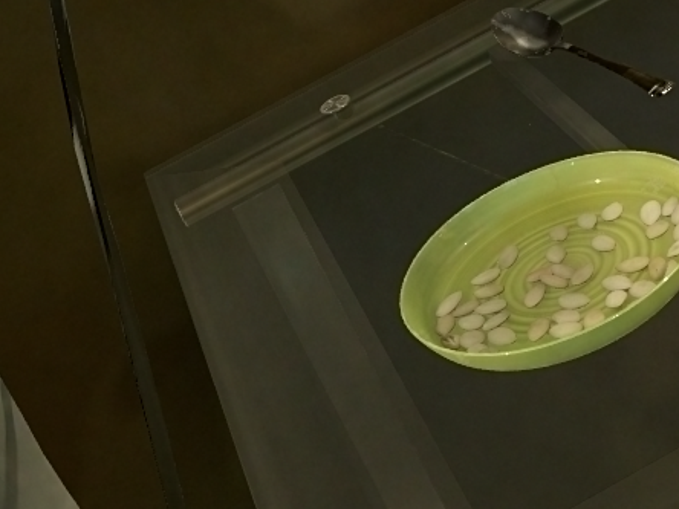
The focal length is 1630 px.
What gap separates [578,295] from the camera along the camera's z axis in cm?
89.1

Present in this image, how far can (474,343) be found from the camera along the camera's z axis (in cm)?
90.0

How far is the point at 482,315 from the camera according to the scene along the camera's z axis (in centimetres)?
92.4

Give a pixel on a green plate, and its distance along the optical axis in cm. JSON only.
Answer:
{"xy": [513, 202], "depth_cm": 99.7}

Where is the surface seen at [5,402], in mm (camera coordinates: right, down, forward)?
(-98, 44, 489)

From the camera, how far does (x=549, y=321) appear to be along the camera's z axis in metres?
0.886

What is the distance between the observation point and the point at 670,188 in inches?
36.97

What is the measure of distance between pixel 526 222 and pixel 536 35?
0.811ft

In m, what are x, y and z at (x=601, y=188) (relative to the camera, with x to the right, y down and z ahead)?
(0.158, -0.040, 0.977)

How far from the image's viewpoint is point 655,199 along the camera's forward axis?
0.942m

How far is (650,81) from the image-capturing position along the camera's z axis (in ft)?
3.477

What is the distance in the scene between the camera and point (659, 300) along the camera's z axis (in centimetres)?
84.5

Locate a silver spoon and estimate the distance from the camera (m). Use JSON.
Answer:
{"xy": [511, 31], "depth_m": 1.192}
